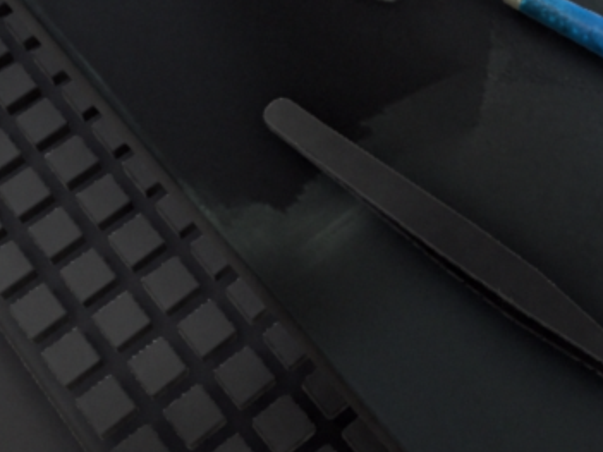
distance from camera to the curved tweezers near x=495, y=263 ... 201 millimeters
depth to pixel x=581, y=449 ... 195 millimeters
the curved tweezers near x=495, y=263 to pixel x=177, y=2 dist ... 104 millimeters
nearest to cam (pixel x=0, y=377|pixel x=177, y=2) ... pixel x=177, y=2
